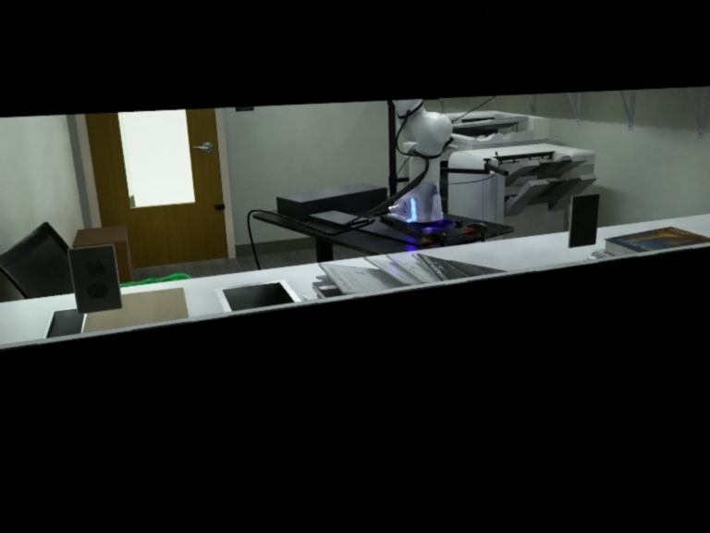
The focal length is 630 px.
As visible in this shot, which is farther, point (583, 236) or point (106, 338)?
point (583, 236)

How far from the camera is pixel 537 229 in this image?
306.5 cm

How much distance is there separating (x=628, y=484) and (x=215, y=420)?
1118mm

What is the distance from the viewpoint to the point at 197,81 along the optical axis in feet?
3.404

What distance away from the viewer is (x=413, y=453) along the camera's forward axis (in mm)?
1391

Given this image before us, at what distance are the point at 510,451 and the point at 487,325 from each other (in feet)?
1.119

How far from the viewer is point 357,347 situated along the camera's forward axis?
1271mm

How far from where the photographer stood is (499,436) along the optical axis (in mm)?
1460

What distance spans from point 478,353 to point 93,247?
0.811 meters

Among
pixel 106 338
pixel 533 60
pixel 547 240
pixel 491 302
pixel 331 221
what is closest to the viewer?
pixel 106 338

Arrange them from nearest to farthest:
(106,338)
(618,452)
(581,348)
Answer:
(106,338) < (581,348) < (618,452)

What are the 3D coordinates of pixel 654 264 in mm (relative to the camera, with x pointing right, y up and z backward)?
(708, 5, -1478)

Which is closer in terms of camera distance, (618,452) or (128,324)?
(128,324)

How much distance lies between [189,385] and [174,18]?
64.4 centimetres

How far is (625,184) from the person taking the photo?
3117mm

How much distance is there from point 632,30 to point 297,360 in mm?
960

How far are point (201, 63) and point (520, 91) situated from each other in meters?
0.616

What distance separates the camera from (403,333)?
1.299 meters

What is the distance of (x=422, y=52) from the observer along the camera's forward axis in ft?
3.780

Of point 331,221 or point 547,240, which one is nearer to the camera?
point 547,240

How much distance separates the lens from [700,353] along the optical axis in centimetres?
161.0

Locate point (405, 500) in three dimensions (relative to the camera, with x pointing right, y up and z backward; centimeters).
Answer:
(11.4, -52.9, -141.8)

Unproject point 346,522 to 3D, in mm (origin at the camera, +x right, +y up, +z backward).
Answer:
(-19, -563, -1379)
